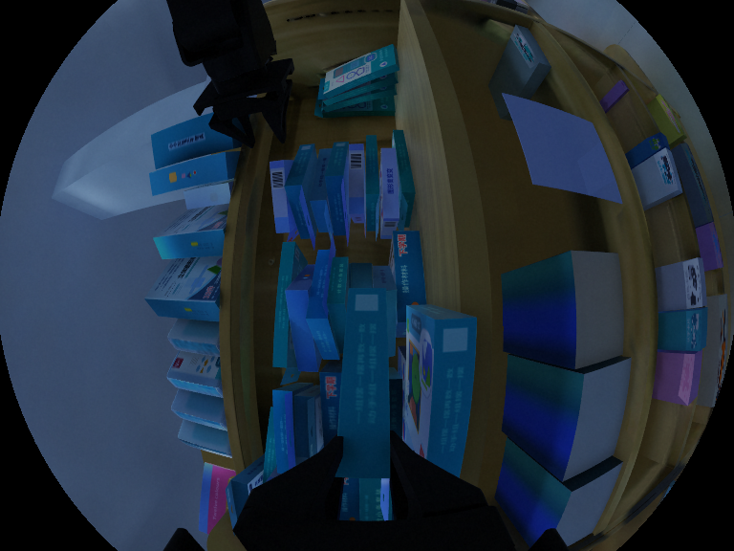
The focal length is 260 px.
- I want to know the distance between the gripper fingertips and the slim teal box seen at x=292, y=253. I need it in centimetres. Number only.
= 27.0
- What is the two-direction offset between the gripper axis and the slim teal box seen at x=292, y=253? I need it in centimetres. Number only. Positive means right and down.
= -10.1, -10.1
